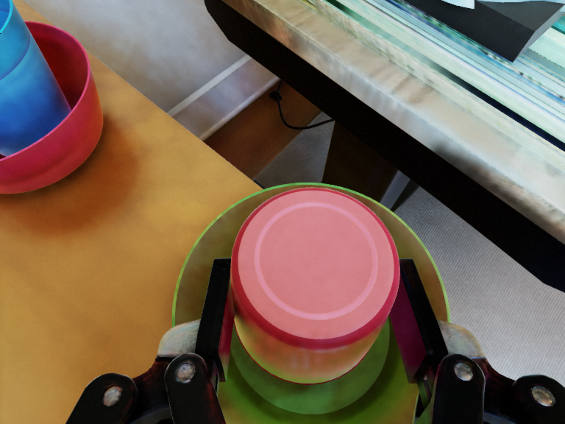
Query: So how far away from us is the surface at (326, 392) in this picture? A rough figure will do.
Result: It's about 0.18 m away.
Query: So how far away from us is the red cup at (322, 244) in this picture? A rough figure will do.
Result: It's about 0.11 m away.
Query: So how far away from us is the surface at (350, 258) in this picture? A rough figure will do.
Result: It's about 0.11 m away.
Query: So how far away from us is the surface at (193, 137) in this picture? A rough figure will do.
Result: It's about 0.25 m away.
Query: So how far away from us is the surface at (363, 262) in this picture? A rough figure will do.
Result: It's about 0.11 m away.
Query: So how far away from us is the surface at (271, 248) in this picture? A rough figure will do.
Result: It's about 0.11 m away.
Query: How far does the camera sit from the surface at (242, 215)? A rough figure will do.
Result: About 0.18 m from the camera.
